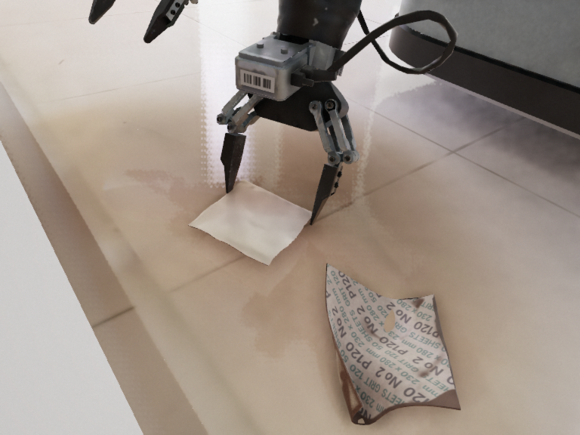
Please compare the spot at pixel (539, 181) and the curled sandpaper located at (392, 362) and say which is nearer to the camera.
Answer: The curled sandpaper located at (392, 362).
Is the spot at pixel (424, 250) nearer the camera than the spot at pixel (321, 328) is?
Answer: Nope.
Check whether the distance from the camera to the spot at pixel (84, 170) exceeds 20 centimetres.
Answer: Yep.
